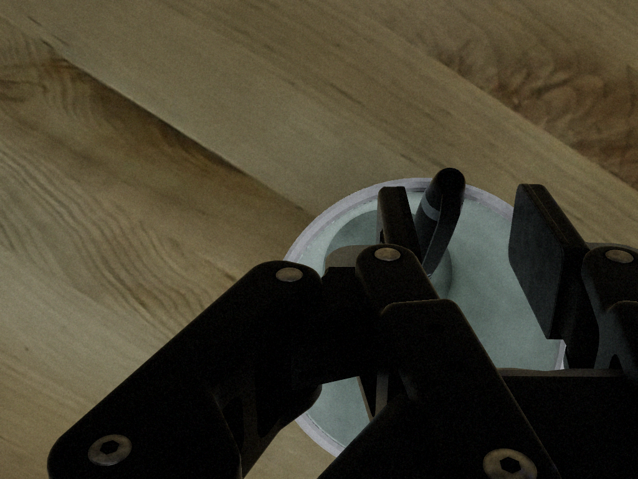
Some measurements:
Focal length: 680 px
Tell me by how much the spot at pixel (x=139, y=273) is farther from the camera than the spot at pixel (x=472, y=443).
a. 342 millimetres
b. 225 millimetres
b
The spot at pixel (x=404, y=403) vs the spot at pixel (x=52, y=209), which is nearer the lens?
a. the spot at pixel (x=404, y=403)
b. the spot at pixel (x=52, y=209)
a
How far is the spot at pixel (x=207, y=27) located from the spot at pixel (x=52, y=209)?
a. 105 millimetres
b. 64 millimetres
a
